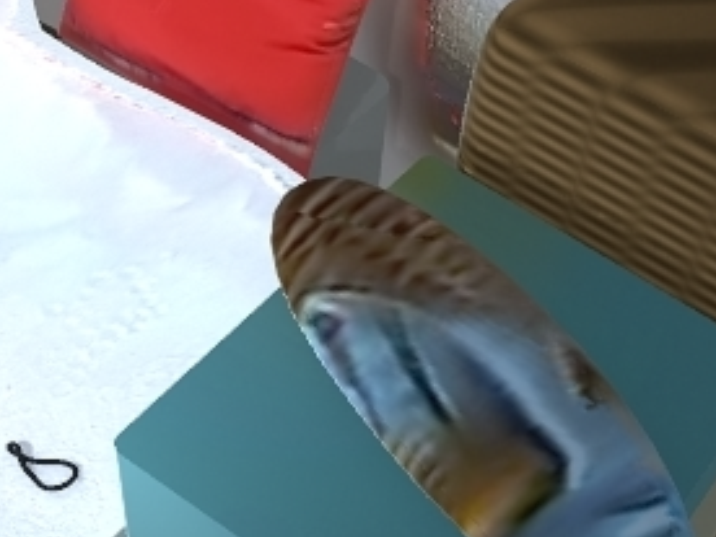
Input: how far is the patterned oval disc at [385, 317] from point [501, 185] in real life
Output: Roughly 22.8 cm.
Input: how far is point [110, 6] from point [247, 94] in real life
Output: Roughly 22.0 cm.
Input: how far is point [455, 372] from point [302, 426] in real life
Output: Roughly 10.5 cm.
